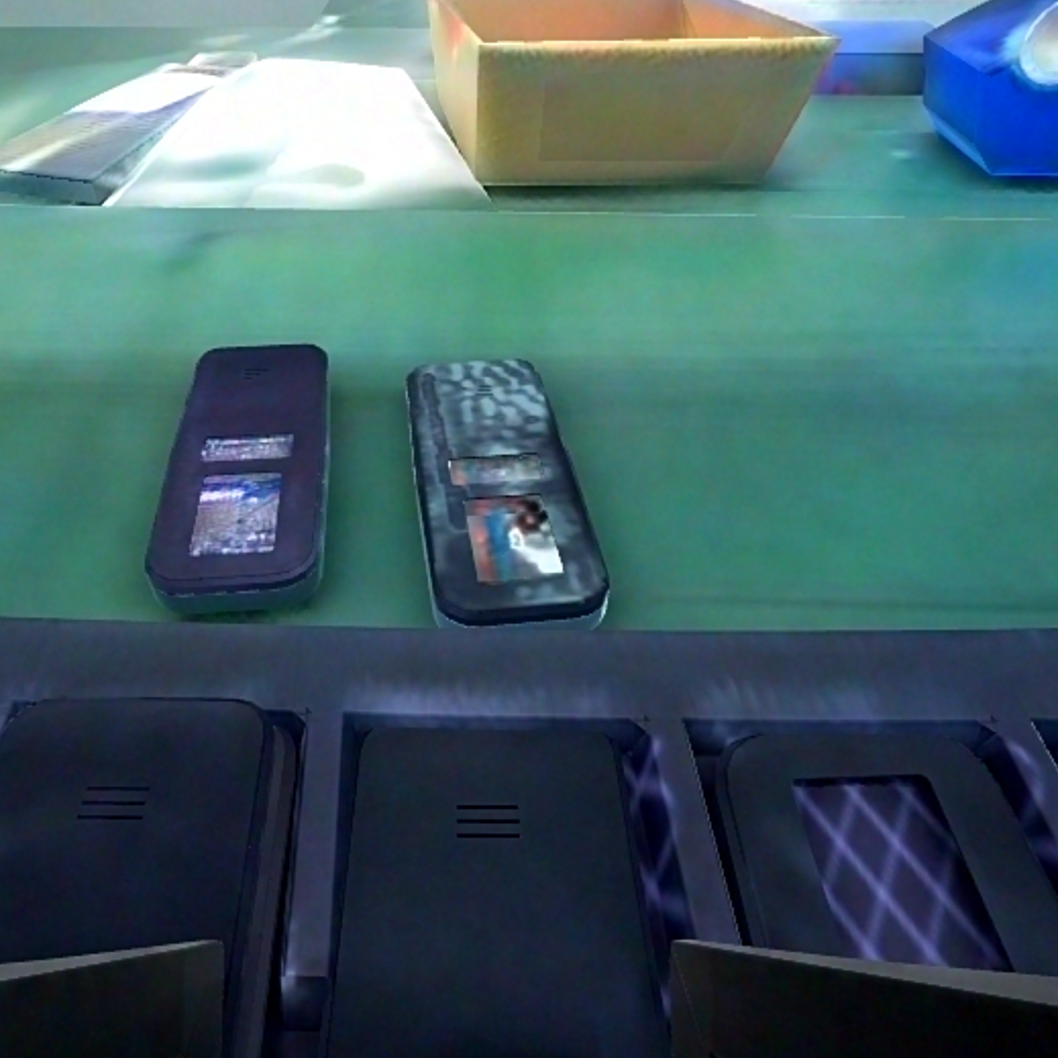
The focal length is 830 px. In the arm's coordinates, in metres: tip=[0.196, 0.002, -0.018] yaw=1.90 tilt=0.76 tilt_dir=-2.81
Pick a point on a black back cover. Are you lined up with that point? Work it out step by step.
Black back cover: pixel (425, 987)
Going straight down, the gripper lands at: (447, 1045)
Offset right in the image ≈ -0.003 m
Offset up in the image ≈ 0.006 m
Image right, in the arm's axes = (cos(yaw), sin(yaw)) = (cos(1.90), sin(1.90)) = (-0.323, 0.946)
Image up, in the arm's axes = (-sin(yaw), cos(yaw)) = (-0.946, -0.323)
Move = offset right × image right + offset up × image up = -0.003 × (-0.323, 0.946) + 0.006 × (-0.946, -0.323) = (-0.005, -0.005) m
New position = tip + move = (0.196, 0.002) + (-0.005, -0.005) = (0.191, -0.003) m
Distance to move = √((-0.005)² + (-0.005)²) = 0.007 m
Lined up (within 0.02 m)? 0.007 < 0.02, so yes
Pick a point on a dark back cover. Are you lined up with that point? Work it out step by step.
Dark back cover: pixel (977, 826)
Going straight down, the gripper lands at: (447, 1045)
Offset right in the image ≈ 0.084 m
Offset up in the image ≈ 0.028 m
Image right, in the arm's axes = (cos(yaw), sin(yaw)) = (cos(1.90), sin(1.90)) = (-0.323, 0.946)
Image up, in the arm's axes = (-sin(yaw), cos(yaw)) = (-0.946, -0.323)
Move = offset right × image right + offset up × image up = 0.084 × (-0.323, 0.946) + 0.028 × (-0.946, -0.323) = (-0.054, 0.070) m
New position = tip + move = (0.196, 0.002) + (-0.054, 0.070) = (0.142, 0.072) m
Distance to move = √((-0.054)² + 0.070²) = 0.088 m
Lined up (within 0.02 m)? 0.088 ≥ 0.02, so no
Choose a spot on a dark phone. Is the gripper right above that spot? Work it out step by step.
Dark phone: pixel (480, 565)
Going straight down, the gripper lands at: (447, 1045)
Offset right in the image ≈ 0.009 m
Offset up in the image ≈ 0.117 m
Image right, in the arm's axes = (cos(yaw), sin(yaw)) = (cos(1.90), sin(1.90)) = (-0.323, 0.946)
Image up, in the arm's axes = (-sin(yaw), cos(yaw)) = (-0.946, -0.323)
Move = offset right × image right + offset up × image up = 0.009 × (-0.323, 0.946) + 0.117 × (-0.946, -0.323) = (-0.114, -0.029) m
New position = tip + move = (0.196, 0.002) + (-0.114, -0.029) = (0.082, -0.027) m
Distance to move = √((-0.114)² + (-0.029)²) = 0.118 m
Lined up (within 0.02 m)? 0.118 ≥ 0.02, so no
